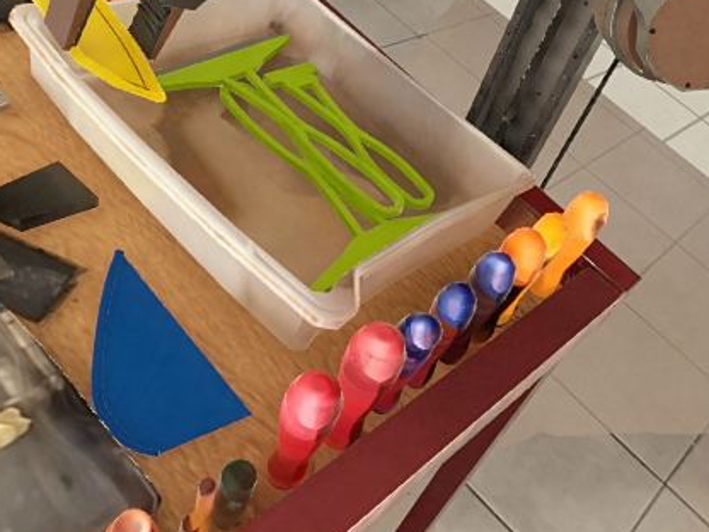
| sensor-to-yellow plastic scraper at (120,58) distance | 465 millimeters. |
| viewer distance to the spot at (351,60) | 665 millimeters. |
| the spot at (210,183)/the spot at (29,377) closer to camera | The spot at (29,377). |
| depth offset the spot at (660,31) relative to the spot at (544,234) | -74 millimeters. |
